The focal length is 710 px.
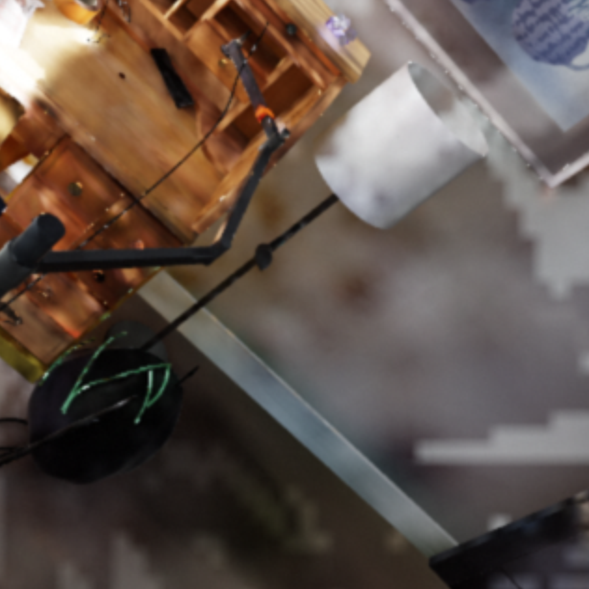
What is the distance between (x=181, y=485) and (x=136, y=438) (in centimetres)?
48.3

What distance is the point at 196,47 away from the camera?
1668 millimetres

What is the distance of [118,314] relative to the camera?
2.317 m

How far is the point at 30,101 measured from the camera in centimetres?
146.7

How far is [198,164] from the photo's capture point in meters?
1.727

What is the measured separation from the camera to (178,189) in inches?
63.51

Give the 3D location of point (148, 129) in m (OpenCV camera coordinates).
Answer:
(-0.351, -0.397, 1.649)

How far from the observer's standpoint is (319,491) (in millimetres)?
2594

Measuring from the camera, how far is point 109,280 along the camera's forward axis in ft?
5.552

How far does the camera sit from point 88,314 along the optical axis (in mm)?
1767

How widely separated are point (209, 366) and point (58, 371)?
31.97 inches

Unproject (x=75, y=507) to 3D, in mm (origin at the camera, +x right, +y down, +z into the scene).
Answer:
(-560, 527, 1881)

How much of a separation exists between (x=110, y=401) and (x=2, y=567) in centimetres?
43.1

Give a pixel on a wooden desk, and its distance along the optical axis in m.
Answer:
(278, 25), 1.566 m
